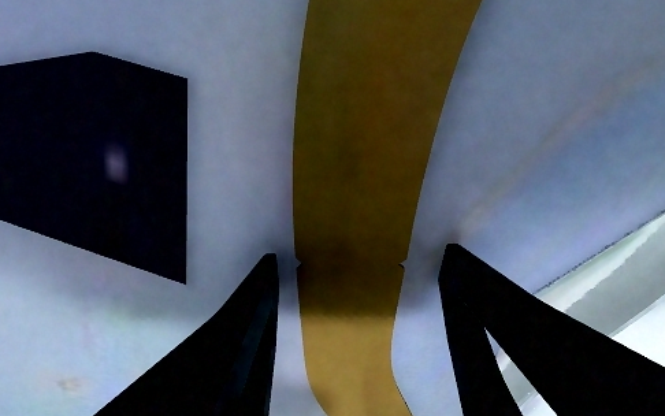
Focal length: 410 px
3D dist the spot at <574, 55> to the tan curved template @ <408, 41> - 3.3 cm
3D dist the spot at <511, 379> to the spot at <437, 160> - 10.1 cm
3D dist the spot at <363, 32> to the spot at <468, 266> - 5.5 cm
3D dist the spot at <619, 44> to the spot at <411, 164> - 4.4 cm
